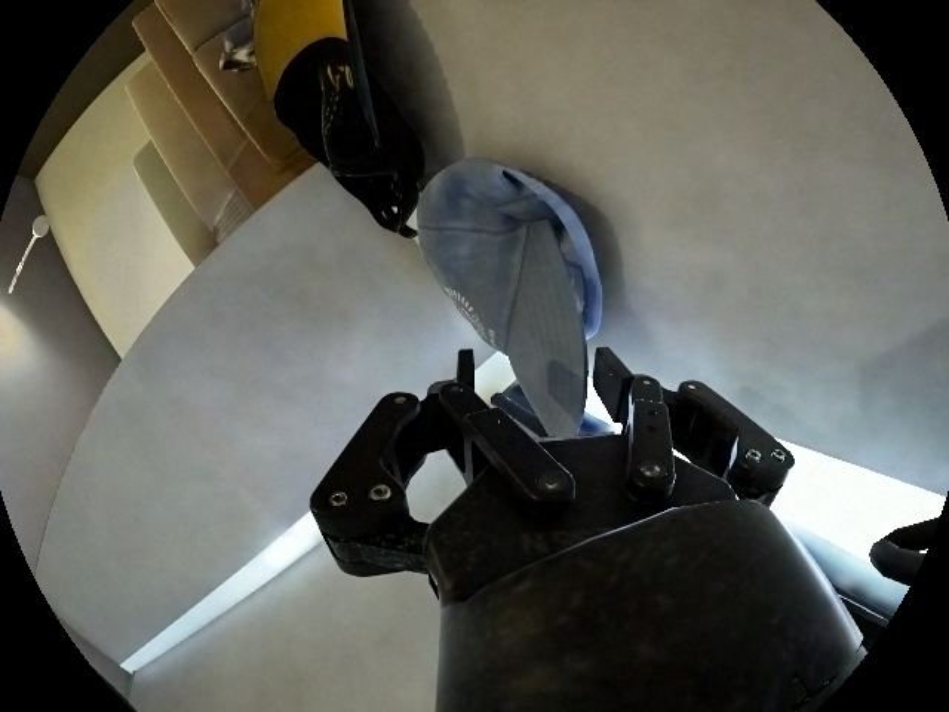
Question: Exercise: find the lateral displacement from the fingertips to the blue-grey cap at (473,251).
Answer: Left by 29 millimetres.

Question: Looking at the image, how far left or right of the fingertips is the spot at pixel (448,275)?
Answer: Left by 46 millimetres.

Question: Test item: indicate whether the spot at pixel (553,417) is located left or right of the gripper.
Answer: Right.

Question: Determine how far the end effector tips are from the spot at pixel (482,300).
Answer: Approx. 68 millimetres.

Question: Vertically, in the gripper's view, how far is the blue-grey cap at (473,251) from the jaws' center line?
Answer: Up by 47 millimetres.

Question: How far to go forward till I'm level with the blue-grey cap at (473,251)?
Answer: Approx. 70 millimetres.

Question: From the hand camera, give the spot at pixel (553,417)'s vertical offset from the gripper centerline.
Answer: Down by 40 millimetres.

